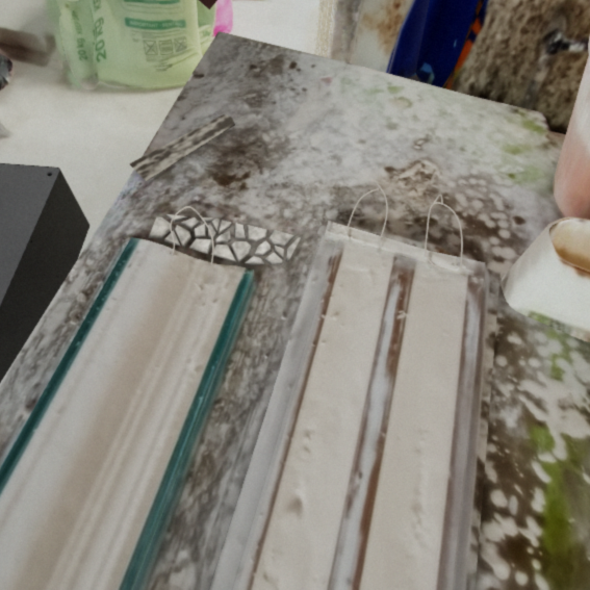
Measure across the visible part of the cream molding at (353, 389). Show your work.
Real size ≈ 17.8 cm
Edge pixels: (274, 383), (490, 400)
Size in the image = sqrt((490 - 274)^2 + (400 - 383)^2) = 217 px
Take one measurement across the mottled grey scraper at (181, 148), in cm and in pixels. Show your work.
Real size ≈ 13.7 cm
Edge pixels: (138, 172), (234, 120)
Size in the image = sqrt((234 - 138)^2 + (172 - 120)^2) = 109 px
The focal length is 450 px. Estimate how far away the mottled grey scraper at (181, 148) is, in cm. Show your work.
Depth = focal length * real size / size in the image = 450 * 13.7 / 109 = 56.6 cm
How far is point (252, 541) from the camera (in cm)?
32.1
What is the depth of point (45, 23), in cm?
160.7
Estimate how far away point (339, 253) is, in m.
0.439
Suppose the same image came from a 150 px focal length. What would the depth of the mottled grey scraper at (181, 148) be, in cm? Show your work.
Depth = focal length * real size / size in the image = 150 * 13.7 / 109 = 18.9 cm
